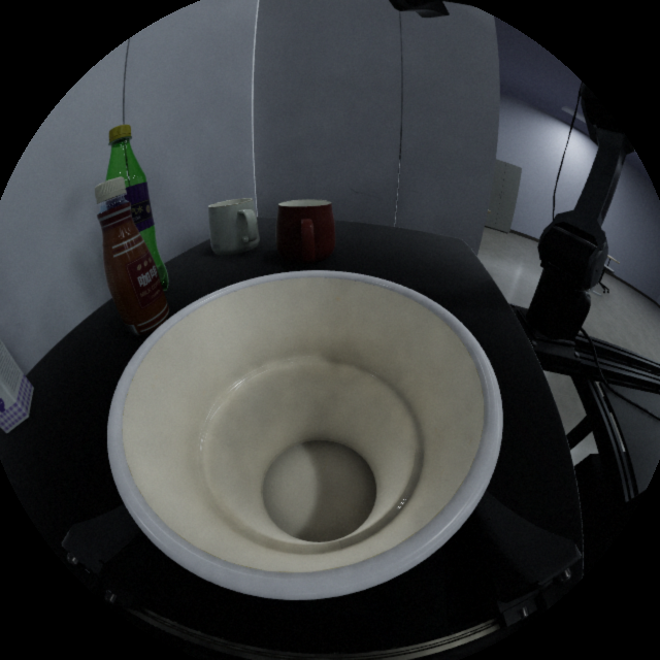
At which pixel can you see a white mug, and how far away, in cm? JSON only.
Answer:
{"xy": [235, 220], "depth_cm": 35.8}

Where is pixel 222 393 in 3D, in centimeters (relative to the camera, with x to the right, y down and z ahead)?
(-3.4, 2.0, 7.0)

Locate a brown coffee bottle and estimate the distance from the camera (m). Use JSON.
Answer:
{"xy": [133, 299], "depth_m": 0.182}

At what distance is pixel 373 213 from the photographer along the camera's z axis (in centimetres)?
60.2

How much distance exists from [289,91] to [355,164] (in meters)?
0.292

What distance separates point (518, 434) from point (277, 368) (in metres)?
0.176

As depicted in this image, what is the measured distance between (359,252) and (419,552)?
1.366 ft

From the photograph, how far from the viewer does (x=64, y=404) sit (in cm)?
12.7

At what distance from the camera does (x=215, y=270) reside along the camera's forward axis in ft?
1.121

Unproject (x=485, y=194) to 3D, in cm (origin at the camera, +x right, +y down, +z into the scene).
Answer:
(40.7, -35.6, 48.1)

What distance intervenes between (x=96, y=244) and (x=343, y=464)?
438 millimetres

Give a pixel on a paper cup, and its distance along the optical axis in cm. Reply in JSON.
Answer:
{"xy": [294, 468], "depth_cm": 9.6}

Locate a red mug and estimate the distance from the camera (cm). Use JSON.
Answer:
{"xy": [305, 220], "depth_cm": 29.2}

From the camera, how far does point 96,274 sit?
0.252 m

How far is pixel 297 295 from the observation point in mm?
73

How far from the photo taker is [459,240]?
1.715ft

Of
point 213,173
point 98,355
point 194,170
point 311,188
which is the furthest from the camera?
point 311,188

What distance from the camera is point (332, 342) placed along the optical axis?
81 mm

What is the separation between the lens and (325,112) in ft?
1.489

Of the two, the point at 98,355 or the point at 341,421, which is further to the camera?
the point at 98,355

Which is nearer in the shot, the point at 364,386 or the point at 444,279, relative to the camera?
the point at 364,386
